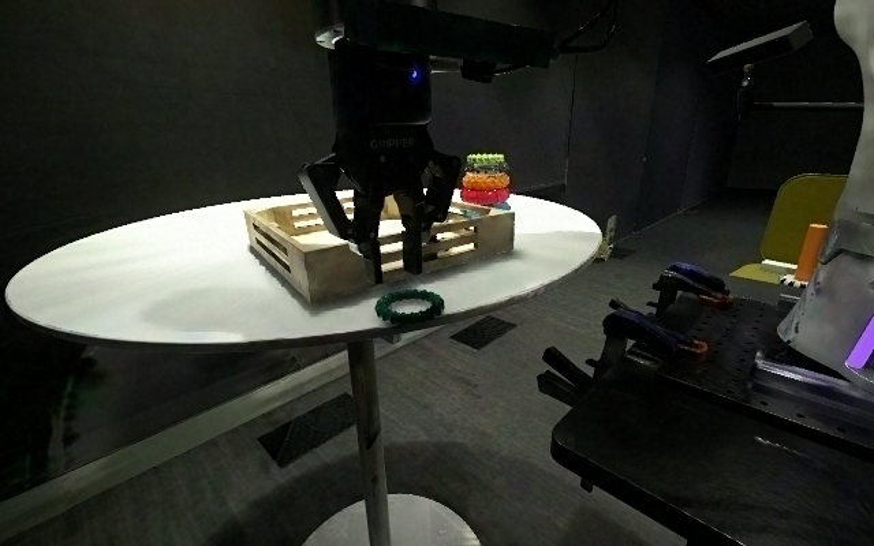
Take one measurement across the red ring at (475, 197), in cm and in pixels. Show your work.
True size ~ 9.0 cm
Opposite edges: (460, 195), (509, 195)
Size in pixels = 509 - 460 = 49 px
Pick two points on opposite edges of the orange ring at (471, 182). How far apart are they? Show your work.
True size ~ 8.5 cm
Opposite edges: (463, 182), (509, 182)
Size in pixels = 509 - 463 = 46 px
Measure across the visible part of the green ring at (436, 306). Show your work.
True size ~ 6.2 cm
Opposite edges: (375, 307), (444, 307)
Size in pixels = 444 - 375 = 69 px
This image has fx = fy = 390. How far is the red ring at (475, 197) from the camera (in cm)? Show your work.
Distance from the camera = focal length * true size / size in pixels = 390 * 9.0 / 49 = 71.6 cm
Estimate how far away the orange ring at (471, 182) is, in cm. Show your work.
Distance from the camera = focal length * true size / size in pixels = 390 * 8.5 / 46 = 72.1 cm
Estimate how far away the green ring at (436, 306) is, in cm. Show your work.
Distance from the camera = focal length * true size / size in pixels = 390 * 6.2 / 69 = 35.0 cm
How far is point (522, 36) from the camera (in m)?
0.23
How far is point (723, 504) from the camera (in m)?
0.28
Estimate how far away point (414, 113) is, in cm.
27.4
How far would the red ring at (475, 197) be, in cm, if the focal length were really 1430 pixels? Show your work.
Distance from the camera = focal length * true size / size in pixels = 1430 * 9.0 / 49 = 262.7 cm
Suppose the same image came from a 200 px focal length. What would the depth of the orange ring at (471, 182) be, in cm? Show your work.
Distance from the camera = focal length * true size / size in pixels = 200 * 8.5 / 46 = 37.0 cm
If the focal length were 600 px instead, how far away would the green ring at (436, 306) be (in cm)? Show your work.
Distance from the camera = focal length * true size / size in pixels = 600 * 6.2 / 69 = 53.9 cm
